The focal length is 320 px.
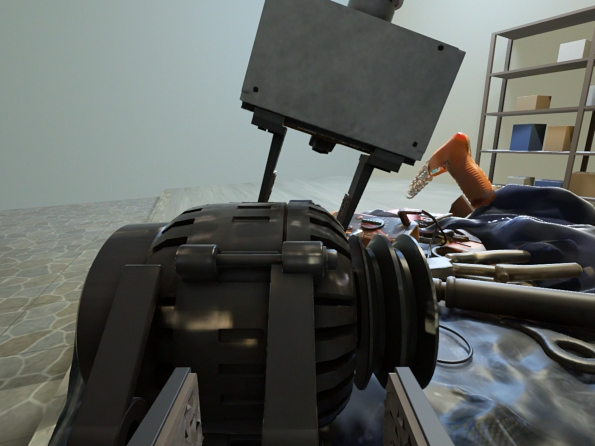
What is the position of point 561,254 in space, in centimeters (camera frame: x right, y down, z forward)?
(29.4, 3.5, 35.8)

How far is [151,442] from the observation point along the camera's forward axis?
6.8 centimetres

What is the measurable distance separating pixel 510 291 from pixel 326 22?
10.98 inches

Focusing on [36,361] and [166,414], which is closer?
[166,414]

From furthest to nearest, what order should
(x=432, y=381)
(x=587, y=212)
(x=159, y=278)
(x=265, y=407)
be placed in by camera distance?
(x=587, y=212) > (x=432, y=381) > (x=159, y=278) > (x=265, y=407)

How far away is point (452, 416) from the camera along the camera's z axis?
0.20 m

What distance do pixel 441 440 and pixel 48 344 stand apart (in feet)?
4.92

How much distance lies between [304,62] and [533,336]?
0.961ft

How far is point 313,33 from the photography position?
0.753 ft

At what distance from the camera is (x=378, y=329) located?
163 mm

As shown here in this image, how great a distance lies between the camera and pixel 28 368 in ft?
3.44

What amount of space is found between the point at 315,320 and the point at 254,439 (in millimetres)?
80

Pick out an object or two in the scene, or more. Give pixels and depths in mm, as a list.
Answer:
- beige pliers (503, 272): 343 mm

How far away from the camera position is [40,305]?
4.754 ft

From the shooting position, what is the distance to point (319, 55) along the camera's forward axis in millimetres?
233

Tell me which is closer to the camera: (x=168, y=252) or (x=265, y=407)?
(x=265, y=407)

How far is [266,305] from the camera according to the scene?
0.14 m

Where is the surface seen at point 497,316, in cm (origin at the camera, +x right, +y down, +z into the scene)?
(18.8, 8.8, 30.3)
